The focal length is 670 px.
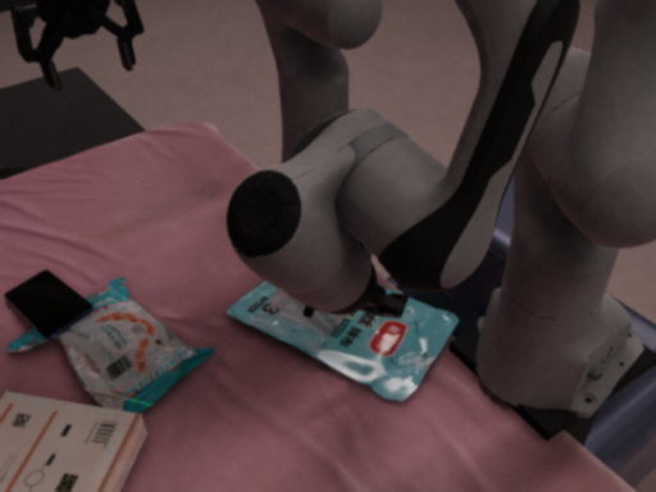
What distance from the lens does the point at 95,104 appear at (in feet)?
6.865

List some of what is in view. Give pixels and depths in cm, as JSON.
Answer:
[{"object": "black smartphone", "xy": [45, 294], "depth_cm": 96.7}]

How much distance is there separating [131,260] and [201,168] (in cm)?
26.8

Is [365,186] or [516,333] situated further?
[516,333]

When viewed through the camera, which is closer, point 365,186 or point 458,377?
point 365,186

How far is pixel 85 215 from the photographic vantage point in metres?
1.135

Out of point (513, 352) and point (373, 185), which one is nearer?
point (373, 185)

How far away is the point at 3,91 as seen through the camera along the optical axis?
2.173 m

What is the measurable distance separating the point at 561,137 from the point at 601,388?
37.3 cm

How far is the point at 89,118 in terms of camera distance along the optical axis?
2024 mm

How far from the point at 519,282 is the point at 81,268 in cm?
66.5

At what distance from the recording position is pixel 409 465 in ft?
2.496

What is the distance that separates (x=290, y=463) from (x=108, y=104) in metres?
1.628

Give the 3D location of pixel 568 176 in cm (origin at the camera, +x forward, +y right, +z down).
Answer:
(57.2, 20.6, -6.0)

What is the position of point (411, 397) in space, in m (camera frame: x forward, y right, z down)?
(0.833, 0.105, 0.190)

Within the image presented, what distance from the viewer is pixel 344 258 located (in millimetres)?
597

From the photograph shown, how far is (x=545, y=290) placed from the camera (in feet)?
2.306

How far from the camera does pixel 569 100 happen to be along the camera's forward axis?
608 millimetres
